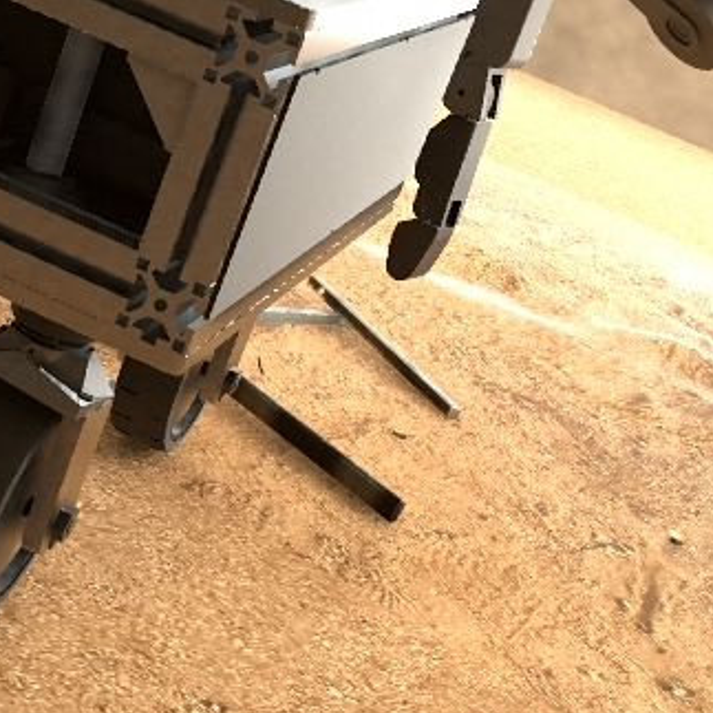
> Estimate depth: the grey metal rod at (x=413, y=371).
Somewhere near 167.9 cm.
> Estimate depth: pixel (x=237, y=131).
Somewhere near 82.4 cm.
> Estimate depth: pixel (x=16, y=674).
Somewhere near 97.0 cm.
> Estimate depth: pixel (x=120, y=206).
Somewhere near 105.1 cm.
